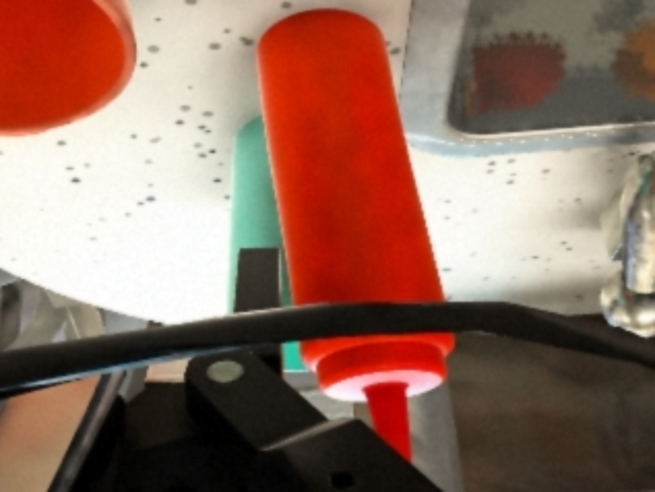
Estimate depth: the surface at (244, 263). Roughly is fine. Depth: 15 cm.
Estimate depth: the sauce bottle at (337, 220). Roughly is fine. Depth: 21 cm.
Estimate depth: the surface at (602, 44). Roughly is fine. Depth: 31 cm.
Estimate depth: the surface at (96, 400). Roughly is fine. Depth: 11 cm.
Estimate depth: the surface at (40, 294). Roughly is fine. Depth: 64 cm.
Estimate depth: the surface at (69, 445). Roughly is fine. Depth: 10 cm.
